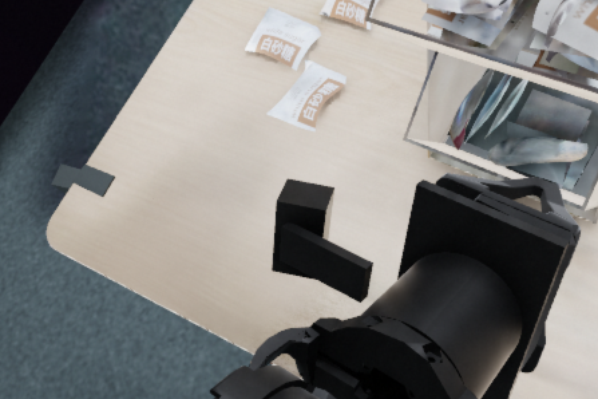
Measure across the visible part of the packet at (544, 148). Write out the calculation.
Actual size ≈ 6.2 cm
Opposite edges: (488, 153), (587, 146)
Apparent size = sqrt((587 - 488)^2 + (153 - 146)^2) = 99 px
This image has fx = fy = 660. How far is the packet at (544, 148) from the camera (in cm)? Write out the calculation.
Depth = focal length * actual size / apparent size = 660 * 6.2 / 99 = 41.3 cm
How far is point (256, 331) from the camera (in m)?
0.51
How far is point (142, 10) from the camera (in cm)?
170.4
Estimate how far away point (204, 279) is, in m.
0.53
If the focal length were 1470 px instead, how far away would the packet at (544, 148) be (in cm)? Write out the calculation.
Depth = focal length * actual size / apparent size = 1470 * 6.2 / 99 = 92.1 cm
